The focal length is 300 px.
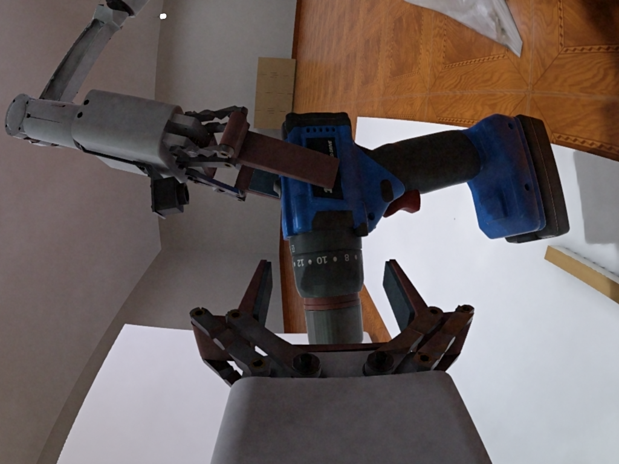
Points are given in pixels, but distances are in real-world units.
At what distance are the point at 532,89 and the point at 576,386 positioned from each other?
475 mm

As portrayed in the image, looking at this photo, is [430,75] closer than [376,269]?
Yes

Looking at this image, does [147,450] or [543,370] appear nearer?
[543,370]

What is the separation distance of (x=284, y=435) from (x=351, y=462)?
21 millimetres

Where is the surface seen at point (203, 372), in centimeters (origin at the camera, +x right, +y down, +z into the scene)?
(-34.2, 45.3, 87.0)

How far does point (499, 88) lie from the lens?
473mm

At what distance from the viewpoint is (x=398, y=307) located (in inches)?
6.58

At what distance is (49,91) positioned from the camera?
8.95 inches

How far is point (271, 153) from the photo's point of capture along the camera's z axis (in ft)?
0.616

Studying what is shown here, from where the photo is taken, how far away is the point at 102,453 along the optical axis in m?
0.512

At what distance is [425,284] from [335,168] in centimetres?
65.1

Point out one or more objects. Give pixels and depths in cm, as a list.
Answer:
- beige wooden strip (572, 263): 28.8 cm
- blue power drill (375, 182): 21.6 cm

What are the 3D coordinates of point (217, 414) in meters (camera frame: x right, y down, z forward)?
(-0.260, 0.516, 0.726)

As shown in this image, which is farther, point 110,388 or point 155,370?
point 155,370

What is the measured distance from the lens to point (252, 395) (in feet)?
0.287

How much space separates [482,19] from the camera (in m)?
0.458

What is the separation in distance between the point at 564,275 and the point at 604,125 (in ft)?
0.724

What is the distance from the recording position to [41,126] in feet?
0.613
